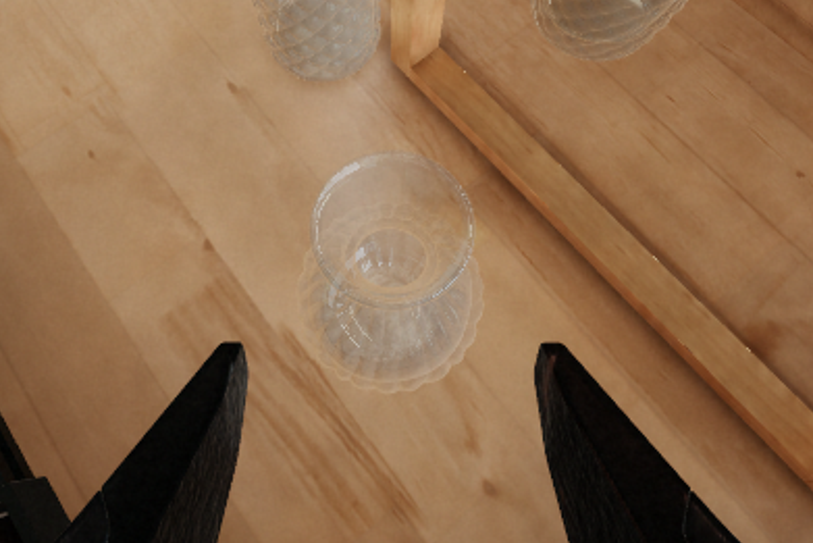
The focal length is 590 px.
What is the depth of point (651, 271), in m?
0.234
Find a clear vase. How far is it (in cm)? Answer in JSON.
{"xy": [414, 221], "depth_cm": 15.3}
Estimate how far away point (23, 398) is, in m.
0.229
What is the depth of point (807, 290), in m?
0.241
